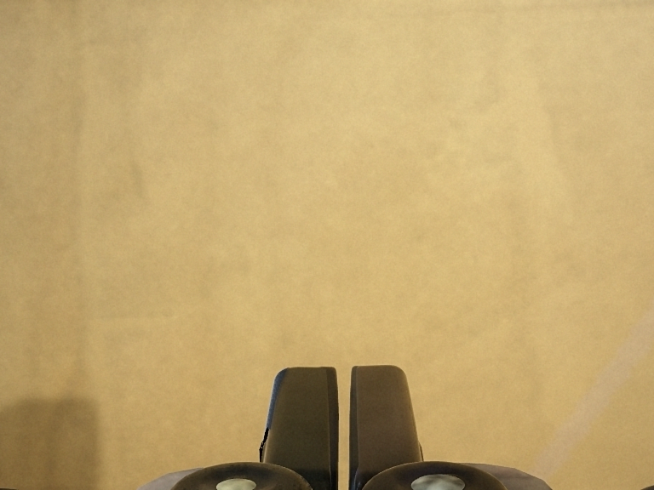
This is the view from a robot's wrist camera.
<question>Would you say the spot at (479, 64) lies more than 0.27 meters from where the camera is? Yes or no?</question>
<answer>no</answer>
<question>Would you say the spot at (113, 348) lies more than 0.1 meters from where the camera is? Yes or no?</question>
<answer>yes</answer>
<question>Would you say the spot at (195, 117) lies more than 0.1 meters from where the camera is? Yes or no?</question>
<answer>yes</answer>
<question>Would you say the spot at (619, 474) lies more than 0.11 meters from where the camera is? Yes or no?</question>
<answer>yes</answer>
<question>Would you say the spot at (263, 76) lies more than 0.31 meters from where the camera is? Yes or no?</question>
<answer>no</answer>
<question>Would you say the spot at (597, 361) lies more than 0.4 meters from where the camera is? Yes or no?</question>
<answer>no</answer>
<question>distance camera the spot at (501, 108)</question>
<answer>0.201 meters</answer>
